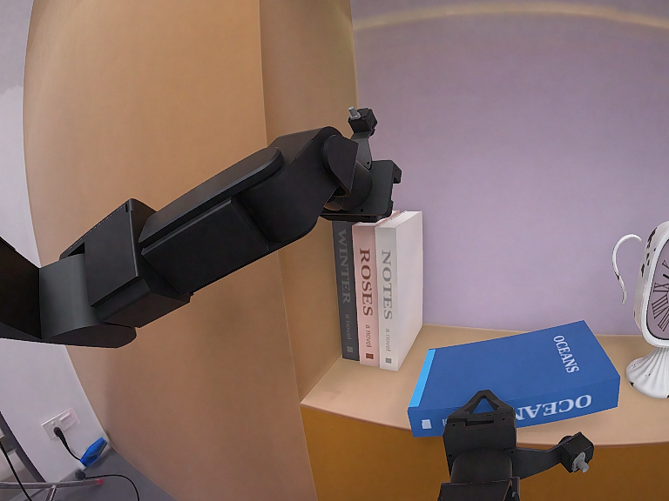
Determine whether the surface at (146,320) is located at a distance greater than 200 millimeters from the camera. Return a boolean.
true
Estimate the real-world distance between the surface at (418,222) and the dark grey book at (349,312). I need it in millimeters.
about 197 millimeters
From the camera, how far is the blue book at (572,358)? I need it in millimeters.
about 316 millimeters
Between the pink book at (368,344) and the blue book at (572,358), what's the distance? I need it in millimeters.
about 310 millimeters
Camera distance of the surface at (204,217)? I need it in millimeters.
about 256 millimeters
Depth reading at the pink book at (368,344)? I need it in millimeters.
about 523 millimeters
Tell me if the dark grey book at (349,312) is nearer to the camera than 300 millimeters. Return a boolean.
false
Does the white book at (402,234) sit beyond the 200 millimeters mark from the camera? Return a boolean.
true
